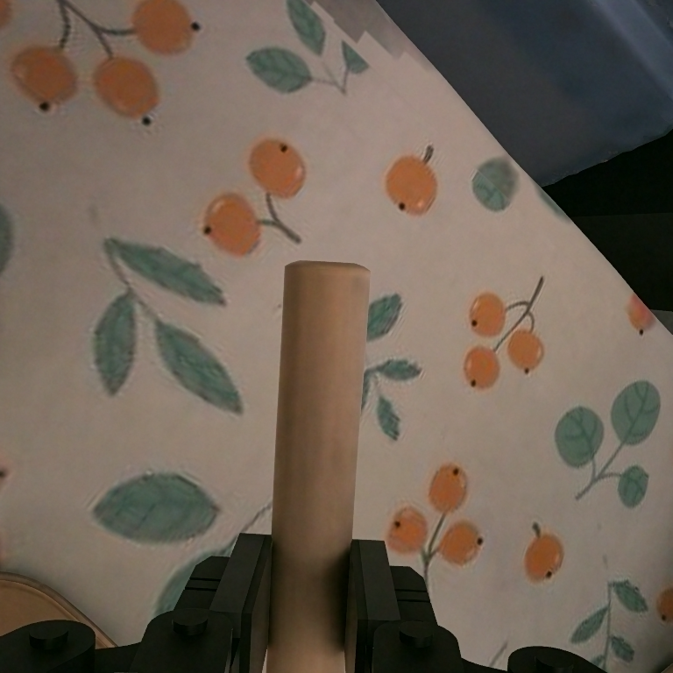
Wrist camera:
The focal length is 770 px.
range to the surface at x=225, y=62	29.4 centimetres
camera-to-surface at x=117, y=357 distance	28.8 centimetres
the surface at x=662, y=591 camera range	43.7 centimetres
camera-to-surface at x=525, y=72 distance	48.4 centimetres
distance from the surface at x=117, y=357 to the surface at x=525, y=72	32.9 centimetres
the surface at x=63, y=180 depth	27.3 centimetres
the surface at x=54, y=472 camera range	28.2 centimetres
